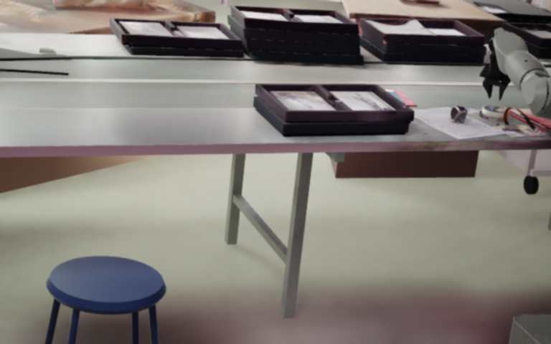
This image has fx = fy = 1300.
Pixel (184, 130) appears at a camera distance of 3.90m.
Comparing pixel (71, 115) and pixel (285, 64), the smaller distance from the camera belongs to pixel (71, 115).
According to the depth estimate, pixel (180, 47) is 4.75m from the camera.
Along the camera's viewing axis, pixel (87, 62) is 4.56m out.
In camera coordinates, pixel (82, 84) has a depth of 4.27m.
